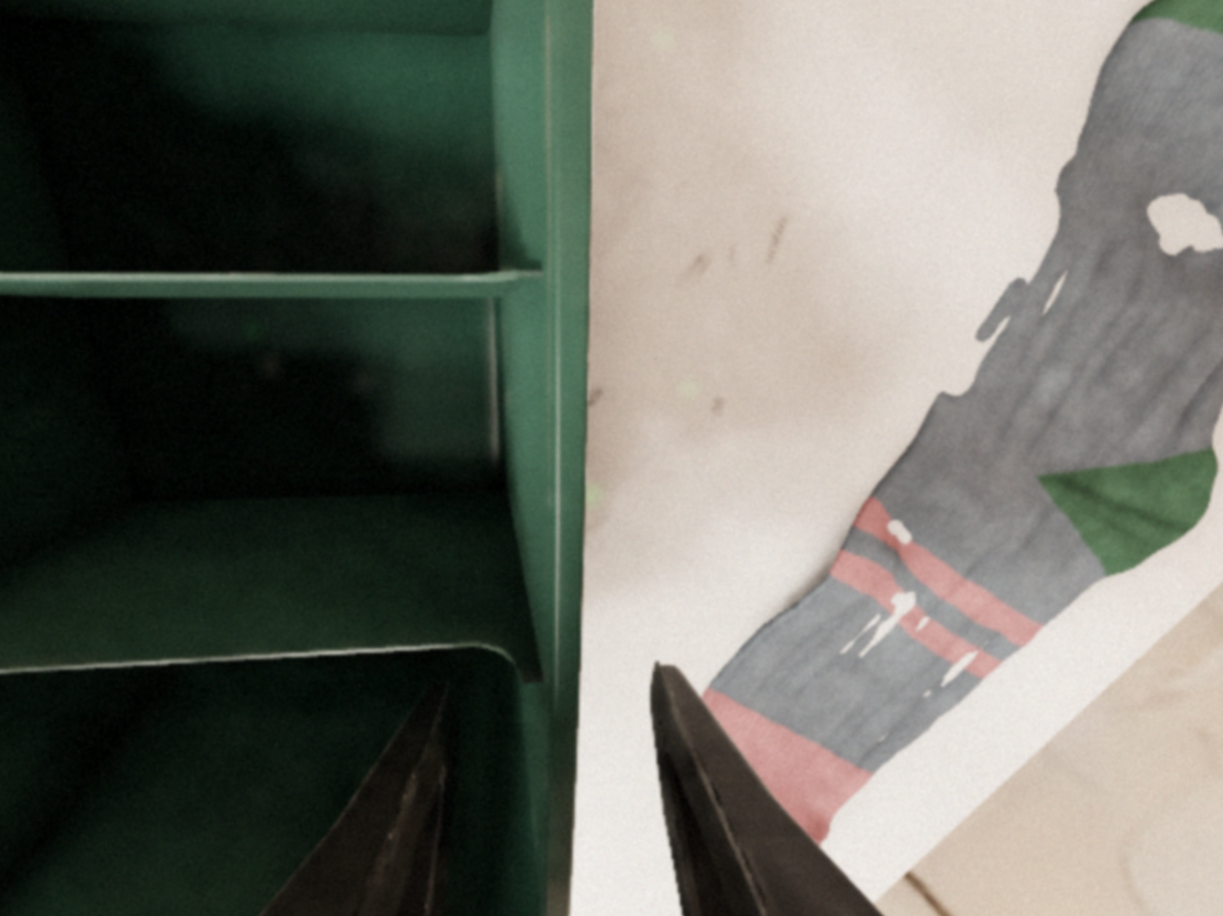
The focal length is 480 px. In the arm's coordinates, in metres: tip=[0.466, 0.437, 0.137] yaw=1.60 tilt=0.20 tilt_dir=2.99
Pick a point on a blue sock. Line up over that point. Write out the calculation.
Blue sock: at (1125, 325)
Where the gripper would land: (546, 551)
Offset right in the picture ≈ 0.175 m
Offset up in the picture ≈ 0.067 m
Picture right, in the arm's axes = (cos(yaw), sin(yaw)) = (cos(1.60), sin(1.60)) = (-0.029, 1.000)
Picture up, in the arm's axes = (-sin(yaw), cos(yaw)) = (-1.000, -0.029)
Move = offset right × picture right + offset up × picture up = 0.175 × (-0.029, 1.000) + 0.067 × (-1.000, -0.029) = (-0.072, 0.173) m
Target = tip + move = (0.466, 0.437) + (-0.072, 0.173) = (0.394, 0.610) m
Length of the move = √((-0.072)² + 0.173²) = 0.187 m
Already lined up (within 0.02 m)? 0.187 ≥ 0.02, so no
